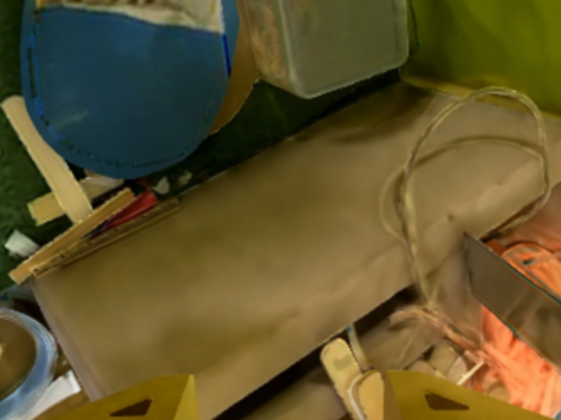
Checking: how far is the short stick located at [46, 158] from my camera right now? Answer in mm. 220mm
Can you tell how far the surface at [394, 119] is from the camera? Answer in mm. 276mm
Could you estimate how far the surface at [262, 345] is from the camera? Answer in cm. 18.4cm
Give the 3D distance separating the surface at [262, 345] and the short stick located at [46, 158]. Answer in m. 0.100m
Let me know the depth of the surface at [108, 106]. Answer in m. 0.223m
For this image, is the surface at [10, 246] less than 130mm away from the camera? no
